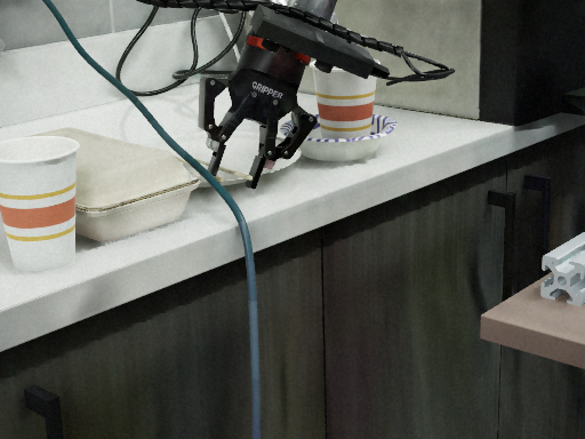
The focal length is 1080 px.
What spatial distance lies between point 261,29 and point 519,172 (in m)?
0.624

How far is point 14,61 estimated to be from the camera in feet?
5.188

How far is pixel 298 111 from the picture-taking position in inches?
47.79

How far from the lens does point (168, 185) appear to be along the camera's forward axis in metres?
1.109

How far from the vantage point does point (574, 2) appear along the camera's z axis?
1.532m

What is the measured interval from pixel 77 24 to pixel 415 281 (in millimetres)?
666

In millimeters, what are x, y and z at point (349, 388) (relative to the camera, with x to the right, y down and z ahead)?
(72, 214, 1371)

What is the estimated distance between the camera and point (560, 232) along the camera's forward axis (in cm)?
170.9

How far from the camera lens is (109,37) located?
1699 millimetres

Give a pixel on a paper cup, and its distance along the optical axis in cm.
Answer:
(25,220), 99.8 cm

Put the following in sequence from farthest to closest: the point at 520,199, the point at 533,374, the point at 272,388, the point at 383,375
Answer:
the point at 533,374
the point at 520,199
the point at 383,375
the point at 272,388

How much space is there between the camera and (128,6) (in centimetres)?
172.8

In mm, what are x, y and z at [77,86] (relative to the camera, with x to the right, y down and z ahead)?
(-334, -206, 1672)

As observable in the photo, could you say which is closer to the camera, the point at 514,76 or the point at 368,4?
the point at 514,76

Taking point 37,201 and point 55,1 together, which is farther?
point 55,1

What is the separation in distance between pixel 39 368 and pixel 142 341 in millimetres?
123

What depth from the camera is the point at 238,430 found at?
1229mm

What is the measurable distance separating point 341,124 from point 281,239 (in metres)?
0.230
